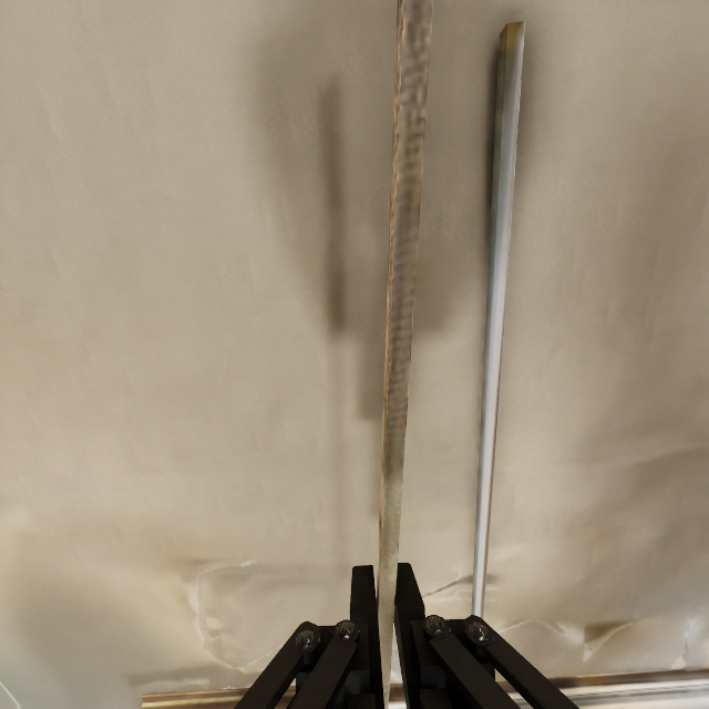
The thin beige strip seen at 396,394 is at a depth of 6.7 cm.
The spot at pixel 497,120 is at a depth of 9.1 cm.
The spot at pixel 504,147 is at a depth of 9.1 cm.
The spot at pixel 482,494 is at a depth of 13.3 cm.
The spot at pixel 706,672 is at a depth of 17.6 cm.
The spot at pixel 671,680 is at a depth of 17.5 cm.
